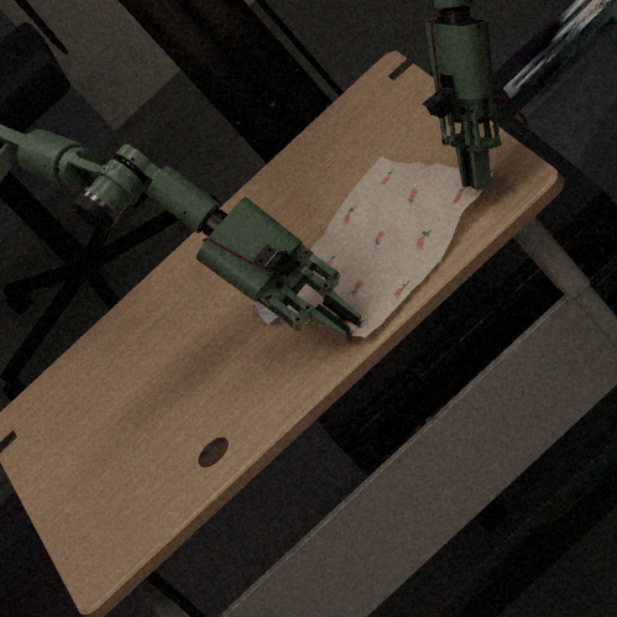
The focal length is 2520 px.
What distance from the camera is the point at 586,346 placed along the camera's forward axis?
3.419 meters

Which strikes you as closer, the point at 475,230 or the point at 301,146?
the point at 475,230

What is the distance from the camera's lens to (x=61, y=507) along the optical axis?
10.861 feet

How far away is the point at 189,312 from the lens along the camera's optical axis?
3452 millimetres

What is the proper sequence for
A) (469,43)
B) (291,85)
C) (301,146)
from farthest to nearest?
(291,85) > (301,146) > (469,43)

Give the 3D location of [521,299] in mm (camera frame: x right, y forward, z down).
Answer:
(320, 3792, -13)

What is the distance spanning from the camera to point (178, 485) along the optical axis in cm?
315.9

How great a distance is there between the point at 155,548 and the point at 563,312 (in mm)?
673

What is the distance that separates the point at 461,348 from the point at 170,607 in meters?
0.605

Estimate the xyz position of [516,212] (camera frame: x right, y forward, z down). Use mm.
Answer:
(255, 3091, -118)

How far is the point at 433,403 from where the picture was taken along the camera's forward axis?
3.752m

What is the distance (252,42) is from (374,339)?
879 mm

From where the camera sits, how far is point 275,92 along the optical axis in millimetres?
3882

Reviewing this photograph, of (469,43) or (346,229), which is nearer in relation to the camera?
(469,43)

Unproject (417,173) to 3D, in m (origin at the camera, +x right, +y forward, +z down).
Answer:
(0.141, 3.264, -0.175)

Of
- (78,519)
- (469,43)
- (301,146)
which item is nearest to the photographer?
(469,43)

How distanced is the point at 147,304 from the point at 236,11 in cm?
51.5

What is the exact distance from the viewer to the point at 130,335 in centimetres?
351.6

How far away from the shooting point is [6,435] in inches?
139.69

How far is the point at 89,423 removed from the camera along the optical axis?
11.213 ft

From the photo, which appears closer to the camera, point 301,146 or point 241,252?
point 241,252

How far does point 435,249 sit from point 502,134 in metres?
0.206

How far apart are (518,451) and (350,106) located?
54.6cm
